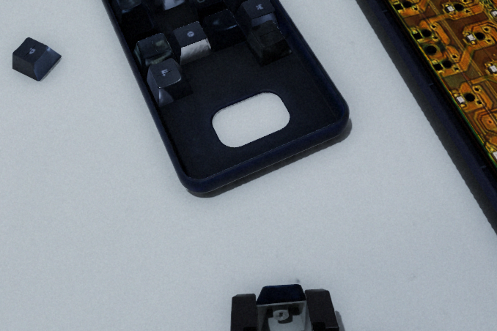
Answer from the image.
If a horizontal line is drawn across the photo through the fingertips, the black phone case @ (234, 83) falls above it.
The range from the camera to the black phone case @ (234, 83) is 24.4 cm.
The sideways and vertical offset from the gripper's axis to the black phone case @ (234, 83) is 1.6 cm to the left and 5.0 cm up.
